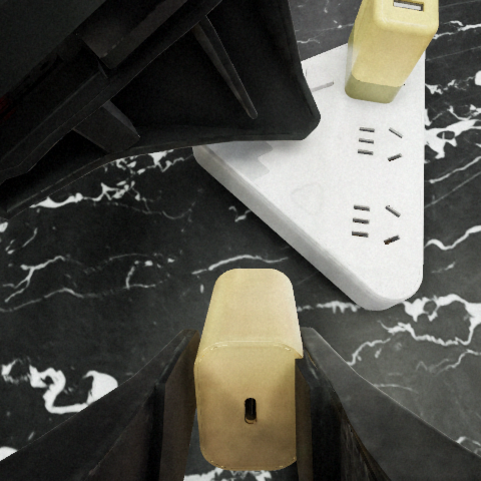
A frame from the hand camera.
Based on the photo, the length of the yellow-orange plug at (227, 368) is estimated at 5.8 cm.
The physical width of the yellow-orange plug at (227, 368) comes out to 2.5 cm.
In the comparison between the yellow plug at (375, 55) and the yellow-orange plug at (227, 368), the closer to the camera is the yellow-orange plug.
